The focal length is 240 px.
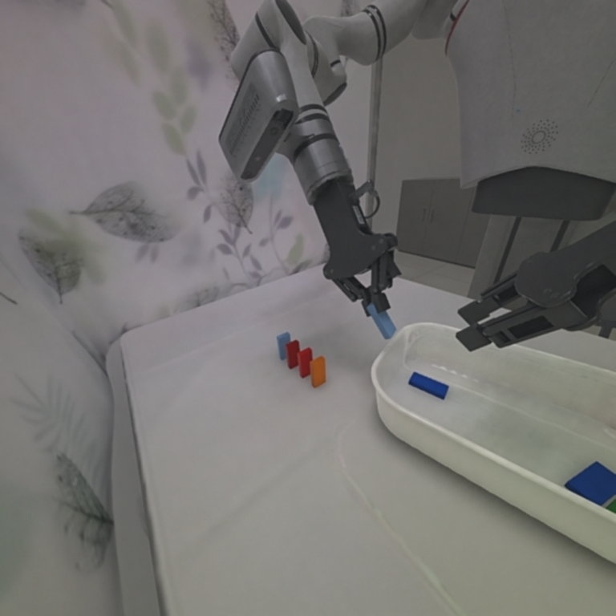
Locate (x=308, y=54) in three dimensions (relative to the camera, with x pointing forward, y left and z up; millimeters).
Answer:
(319, -1, 340)

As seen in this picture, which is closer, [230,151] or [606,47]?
[230,151]

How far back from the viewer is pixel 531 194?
39.6 cm

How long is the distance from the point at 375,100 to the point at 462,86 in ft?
2.01

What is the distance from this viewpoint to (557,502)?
162 millimetres

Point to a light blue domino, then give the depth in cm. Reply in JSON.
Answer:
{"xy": [388, 330], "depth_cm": 26.2}

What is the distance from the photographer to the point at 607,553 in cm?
16.0

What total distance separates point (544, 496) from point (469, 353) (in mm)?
164

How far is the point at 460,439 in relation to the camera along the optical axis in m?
0.19

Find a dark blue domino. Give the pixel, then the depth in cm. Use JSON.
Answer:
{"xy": [440, 393], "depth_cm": 28.5}

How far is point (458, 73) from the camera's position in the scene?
414mm

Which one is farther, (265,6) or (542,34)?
(542,34)

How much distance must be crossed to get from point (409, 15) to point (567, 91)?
28.9cm

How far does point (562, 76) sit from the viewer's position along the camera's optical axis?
304 mm

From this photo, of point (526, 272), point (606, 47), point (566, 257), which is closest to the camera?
point (566, 257)

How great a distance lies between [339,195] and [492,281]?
55.8cm

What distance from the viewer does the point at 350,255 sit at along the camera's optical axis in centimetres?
26.0

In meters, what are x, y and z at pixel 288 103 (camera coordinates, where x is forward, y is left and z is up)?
(0.175, 0.014, 0.150)

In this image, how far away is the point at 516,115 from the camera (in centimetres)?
35.1

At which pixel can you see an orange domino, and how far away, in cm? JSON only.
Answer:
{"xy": [318, 380], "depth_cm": 31.6}
